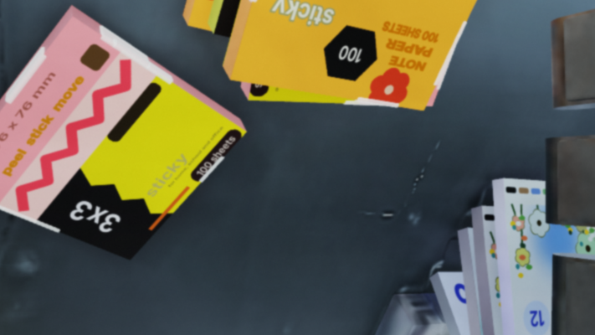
d_depth(the white box @ [474, 316], the surface at [117, 132])	4 inches
straight-line distance the surface at [207, 157] to the white box @ [474, 316]	7 inches
camera range to the surface at [572, 316]	7 inches
